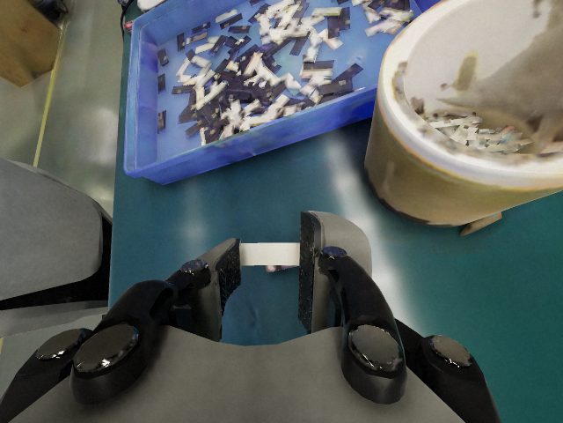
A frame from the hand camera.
What is the Euclidean distance between the blue tray located at (172, 17) and the spot at pixel (531, 354)?
A) 88 cm B) 50 cm
Answer:
B
Find the depth of the spot at pixel (553, 77).
A) 11 cm B) 23 cm
Answer:
A
what is distance of the flat rectangular strip located at (391, 14) to the camera
A) 8 cm B) 35 cm C) 13 cm D) 21 cm
Answer:
D
How far off is the cream rectangular strip located at (271, 79) from whoever took this picture?
A) 13 cm B) 23 cm
Answer:
B
